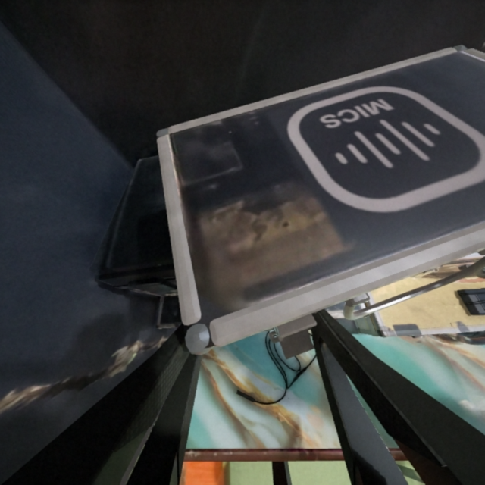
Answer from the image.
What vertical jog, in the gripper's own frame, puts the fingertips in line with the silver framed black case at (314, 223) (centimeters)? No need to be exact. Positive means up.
5
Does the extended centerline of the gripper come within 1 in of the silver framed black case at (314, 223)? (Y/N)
N
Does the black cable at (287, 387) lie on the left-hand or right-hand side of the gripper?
right
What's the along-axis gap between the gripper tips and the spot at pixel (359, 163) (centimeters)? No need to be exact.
4
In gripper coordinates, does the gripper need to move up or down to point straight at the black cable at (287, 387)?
down
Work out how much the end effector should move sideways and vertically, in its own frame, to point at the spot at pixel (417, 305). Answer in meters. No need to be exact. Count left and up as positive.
-0.36, -0.20
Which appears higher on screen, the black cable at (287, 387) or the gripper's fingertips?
the gripper's fingertips
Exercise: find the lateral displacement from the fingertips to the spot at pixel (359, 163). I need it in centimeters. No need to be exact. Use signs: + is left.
-6
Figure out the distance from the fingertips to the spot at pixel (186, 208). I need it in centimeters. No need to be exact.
7
